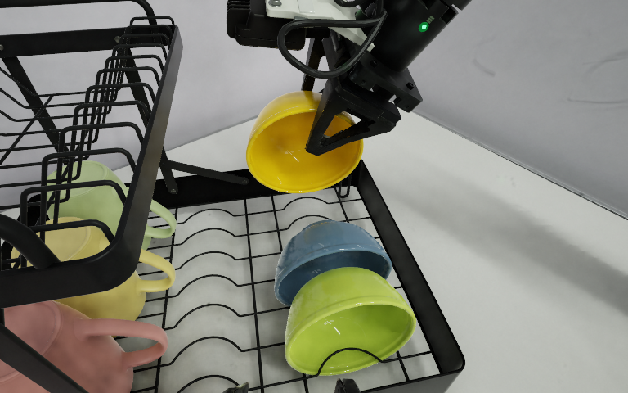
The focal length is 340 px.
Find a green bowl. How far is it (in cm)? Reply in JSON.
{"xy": [333, 319], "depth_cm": 34.0}
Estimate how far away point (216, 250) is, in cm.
43.5
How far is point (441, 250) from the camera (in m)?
0.440
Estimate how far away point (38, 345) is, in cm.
21.7
